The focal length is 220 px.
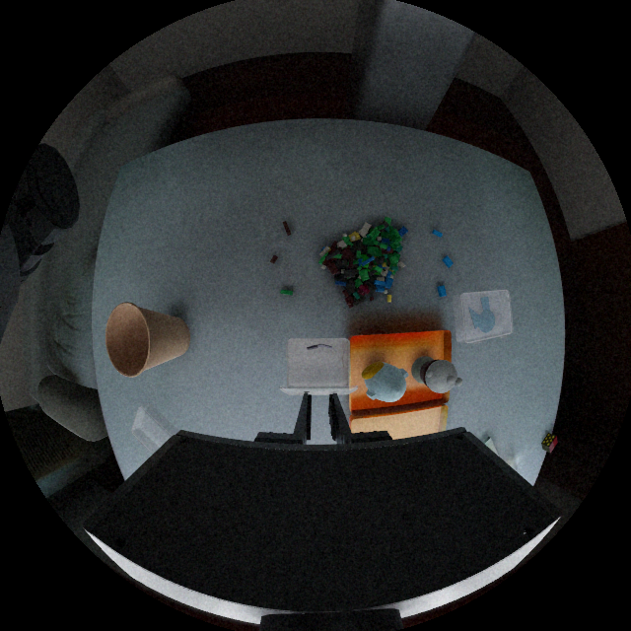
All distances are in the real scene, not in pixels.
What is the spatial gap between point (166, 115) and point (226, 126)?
1.512 feet

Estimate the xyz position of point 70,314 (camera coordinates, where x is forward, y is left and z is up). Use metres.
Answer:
(0.596, 1.147, 0.007)

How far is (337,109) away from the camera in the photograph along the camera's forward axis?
106.3 cm

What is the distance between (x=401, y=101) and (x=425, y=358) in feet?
1.372

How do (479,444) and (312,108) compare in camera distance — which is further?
(312,108)

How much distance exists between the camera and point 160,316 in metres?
0.198

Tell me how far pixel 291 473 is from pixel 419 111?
1.668ft

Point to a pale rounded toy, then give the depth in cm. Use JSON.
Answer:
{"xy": [384, 381], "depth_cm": 19.0}

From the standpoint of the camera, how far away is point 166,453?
7.6 centimetres

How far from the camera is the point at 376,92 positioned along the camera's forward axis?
22.7 cm

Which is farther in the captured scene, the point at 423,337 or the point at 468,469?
the point at 423,337

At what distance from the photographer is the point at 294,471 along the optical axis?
3.08 inches

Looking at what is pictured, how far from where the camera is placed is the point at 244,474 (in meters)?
0.073

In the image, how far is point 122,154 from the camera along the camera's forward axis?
24.99 inches

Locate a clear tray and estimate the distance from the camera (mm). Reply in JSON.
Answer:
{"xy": [471, 312], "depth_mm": 228}

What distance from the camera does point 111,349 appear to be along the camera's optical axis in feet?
0.549

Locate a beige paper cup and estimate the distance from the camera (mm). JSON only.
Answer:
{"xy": [131, 325], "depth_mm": 199}

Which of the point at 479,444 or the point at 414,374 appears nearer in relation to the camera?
the point at 479,444

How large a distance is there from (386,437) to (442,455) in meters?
0.034

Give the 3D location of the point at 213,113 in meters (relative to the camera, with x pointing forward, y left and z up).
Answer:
(1.067, 0.762, 1.507)
